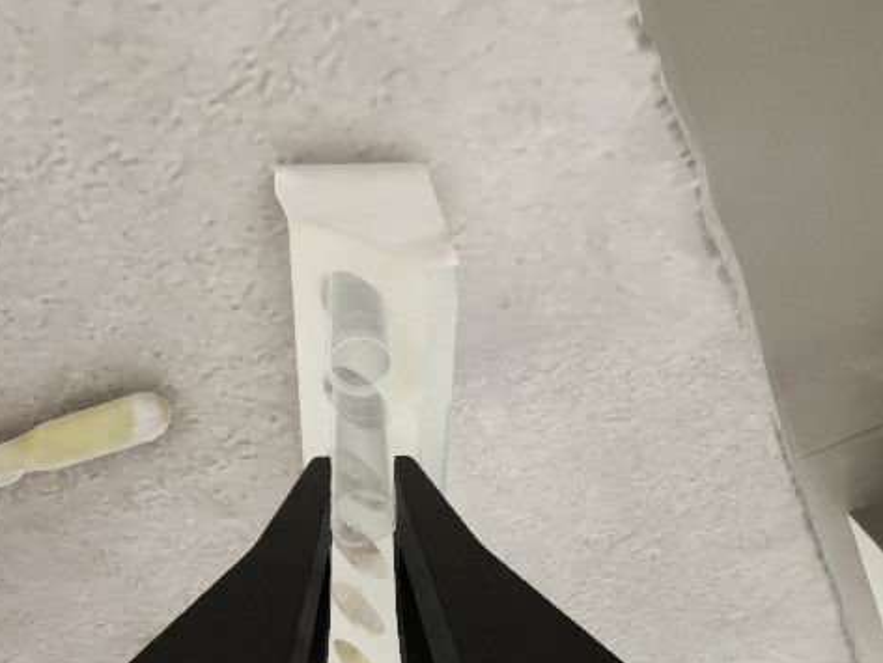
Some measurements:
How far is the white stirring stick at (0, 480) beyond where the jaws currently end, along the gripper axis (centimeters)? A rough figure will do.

Close to 7 centimeters.

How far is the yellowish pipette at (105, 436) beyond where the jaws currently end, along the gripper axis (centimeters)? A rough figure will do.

Close to 6 centimeters.

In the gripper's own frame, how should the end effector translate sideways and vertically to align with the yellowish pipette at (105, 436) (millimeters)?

It's 69 millimeters left and 36 millimeters down.

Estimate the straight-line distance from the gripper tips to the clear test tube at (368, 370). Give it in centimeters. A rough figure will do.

Distance is 2 centimeters.

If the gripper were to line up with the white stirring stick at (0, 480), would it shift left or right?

My answer: left.

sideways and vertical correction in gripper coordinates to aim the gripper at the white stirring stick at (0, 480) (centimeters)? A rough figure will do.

The gripper should go 11 centimeters left and 6 centimeters down.

